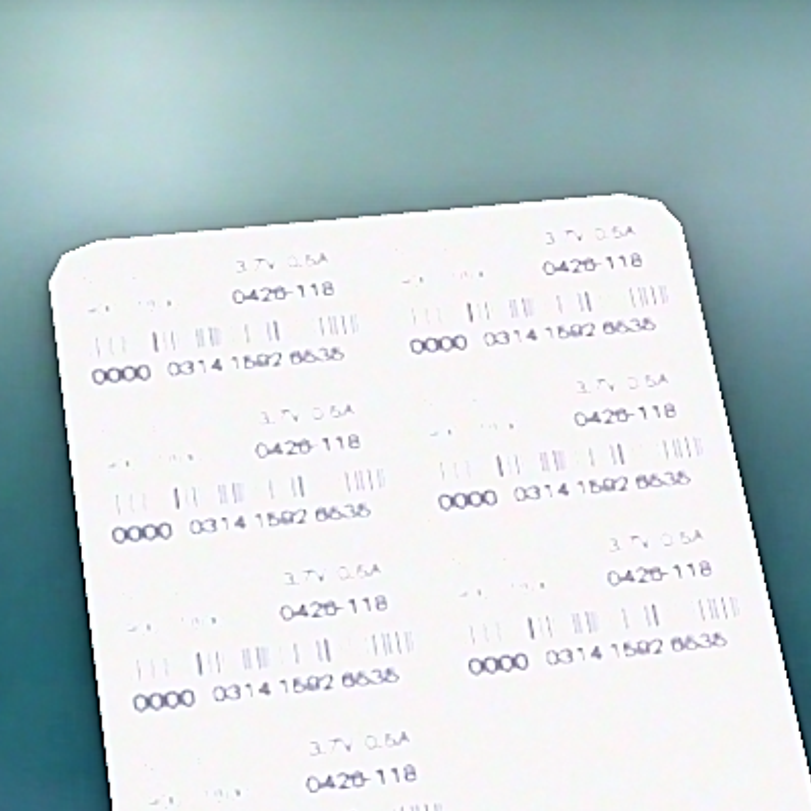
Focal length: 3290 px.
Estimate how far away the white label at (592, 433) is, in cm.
48.9
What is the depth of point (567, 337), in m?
0.49
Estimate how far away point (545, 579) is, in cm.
46.9
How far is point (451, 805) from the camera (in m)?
0.45
